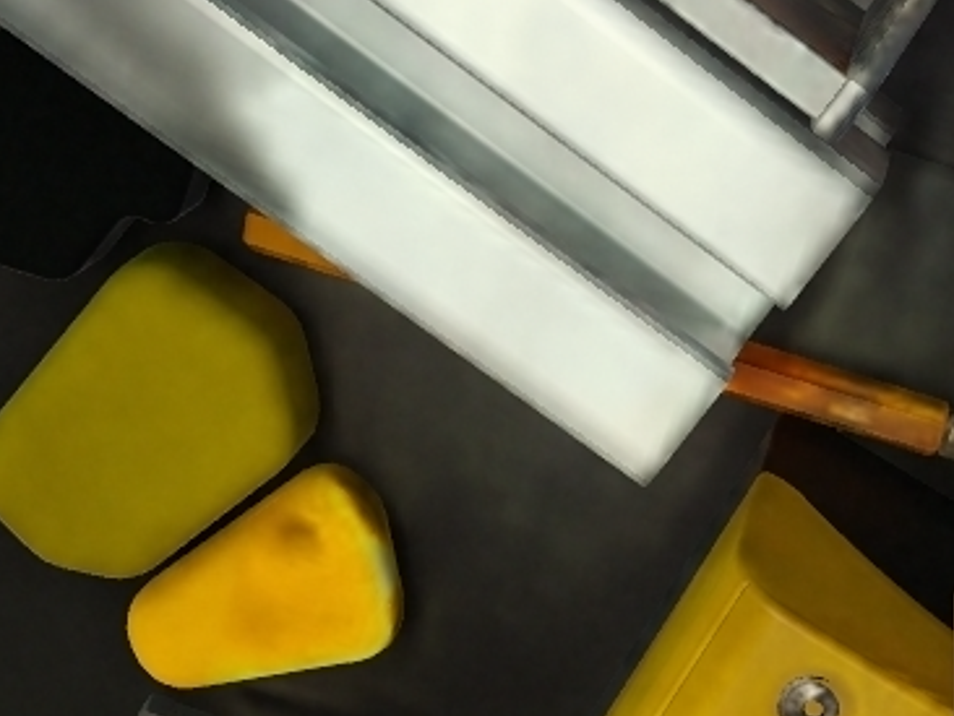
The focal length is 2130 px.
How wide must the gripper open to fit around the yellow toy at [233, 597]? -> roughly 2.2 cm
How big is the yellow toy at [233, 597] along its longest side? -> Best guess, 3.4 cm.
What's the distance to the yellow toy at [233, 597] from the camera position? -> The yellow toy at [233, 597] sits about 27.1 cm away.
